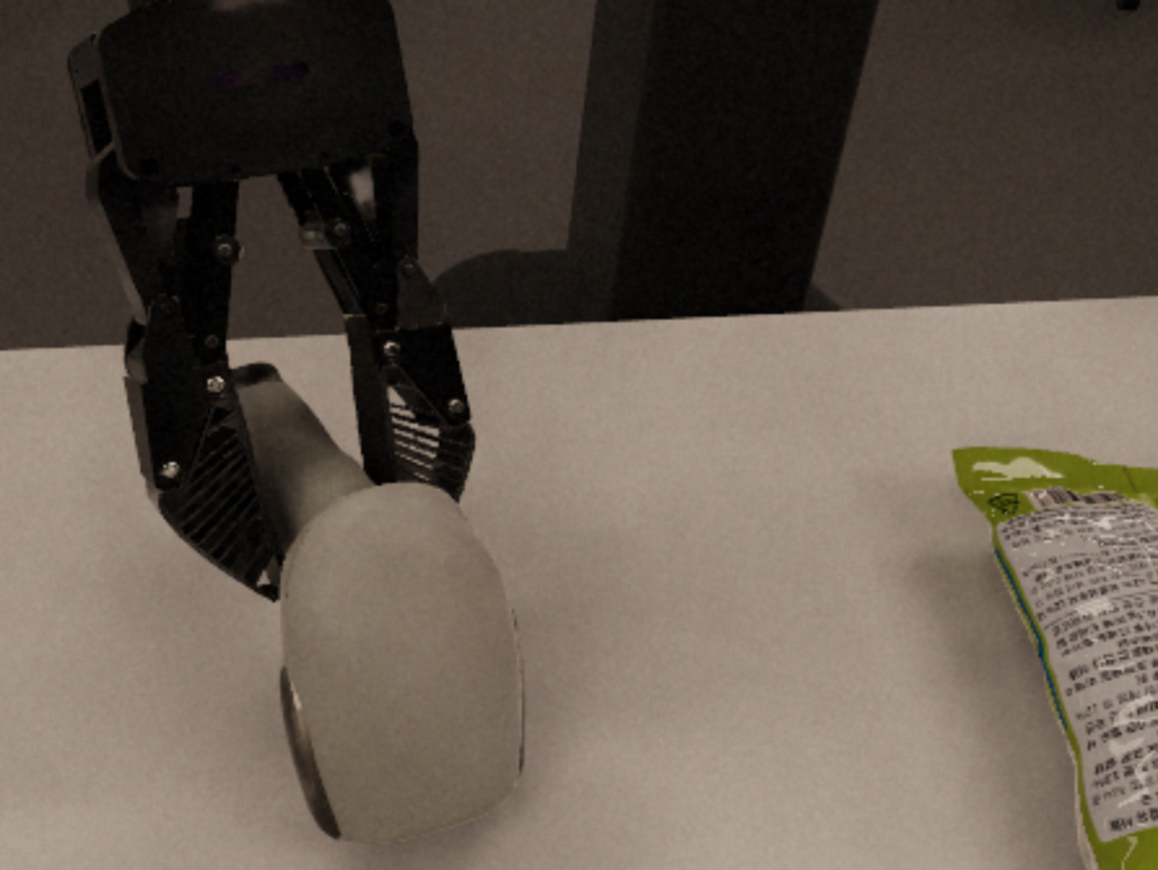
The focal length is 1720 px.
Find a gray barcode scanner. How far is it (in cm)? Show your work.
Position in the image: (414, 624)
Edge pixels: (280, 608), (500, 576)
Apparent size = sqrt((500 - 280)^2 + (608 - 576)^2) = 222 px
True size ≈ 6.1 cm
Depth = focal length * true size / apparent size = 1720 * 6.1 / 222 = 47.3 cm
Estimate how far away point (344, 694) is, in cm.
45.9
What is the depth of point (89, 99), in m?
0.484
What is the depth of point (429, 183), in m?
2.190
